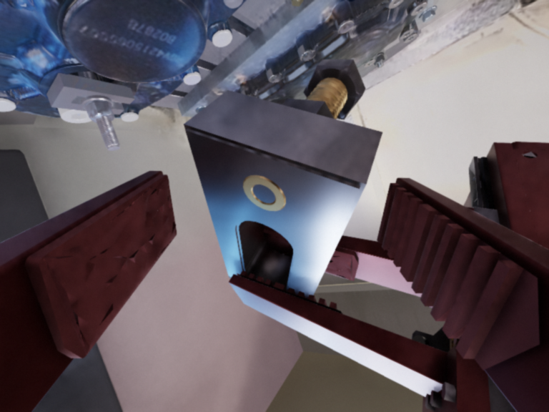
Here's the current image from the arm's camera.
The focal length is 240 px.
Q1. How much extra distance from the camera does the spot at column 363, row 373 have compared with the spot at column 53, row 242? A rough figure will do. Tell me briefly.
A1. The spot at column 363, row 373 sits 134 cm further back.

Q2. How much extra distance from the camera does the spot at column 93, row 375 have compared with the spot at column 376, row 355? A rough figure will do. Tell me briefly.
A2. The spot at column 93, row 375 sits 60 cm further back.

Q3. How much extra distance from the camera does the spot at column 164, row 55 have compared with the spot at column 407, row 363? A rough figure will do. Tell me briefly.
A3. The spot at column 164, row 55 sits 18 cm further back.

Q4. Any idea how far the spot at column 93, row 375 is from the metal clamp located at column 295, row 187? A rough figure will do. Tell me briefly.
A4. About 94 cm, straight-line.

Q5. Give the depth of the metal clamp located at column 295, row 187 relative to the camera. A rough figure will do. Tell me briefly.
A5. Looks like 5 cm.

Q6. How far off is the spot at column 94, row 247 from whoever took this picture? A rough figure will do. Tell me briefly.
A6. Looks like 4 cm.

